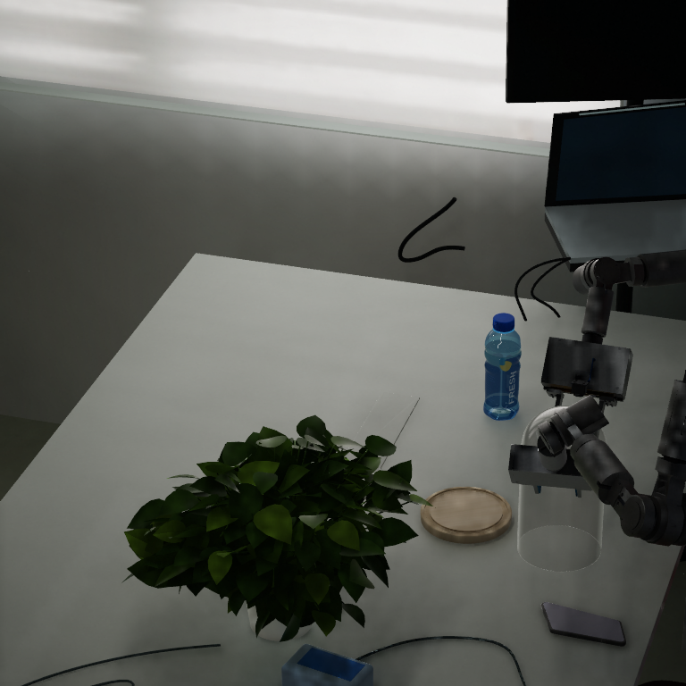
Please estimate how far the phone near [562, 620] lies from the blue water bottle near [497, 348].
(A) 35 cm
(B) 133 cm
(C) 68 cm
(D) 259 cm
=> (C) 68 cm
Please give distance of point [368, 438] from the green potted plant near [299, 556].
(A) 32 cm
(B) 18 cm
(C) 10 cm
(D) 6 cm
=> (A) 32 cm
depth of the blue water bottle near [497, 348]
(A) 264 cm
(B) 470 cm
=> (B) 470 cm
